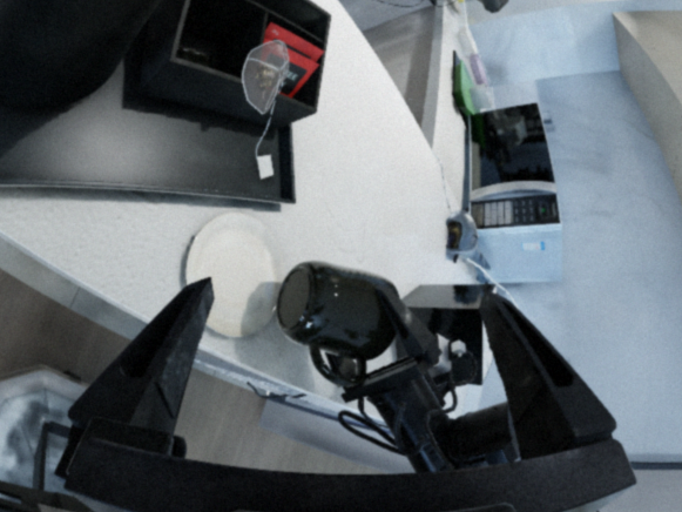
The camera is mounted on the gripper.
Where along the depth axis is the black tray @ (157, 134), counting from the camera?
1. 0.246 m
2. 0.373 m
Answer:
1. 0.246 m
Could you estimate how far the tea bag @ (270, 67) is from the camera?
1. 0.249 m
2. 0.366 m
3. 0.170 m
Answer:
1. 0.249 m
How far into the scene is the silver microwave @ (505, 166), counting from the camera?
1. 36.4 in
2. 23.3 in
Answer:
1. 36.4 in
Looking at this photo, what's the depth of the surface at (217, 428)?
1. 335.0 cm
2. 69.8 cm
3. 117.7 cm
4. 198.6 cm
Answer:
3. 117.7 cm
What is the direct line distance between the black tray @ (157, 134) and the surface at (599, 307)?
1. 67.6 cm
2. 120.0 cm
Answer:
2. 120.0 cm
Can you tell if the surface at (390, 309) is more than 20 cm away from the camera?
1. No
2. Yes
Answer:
2. Yes
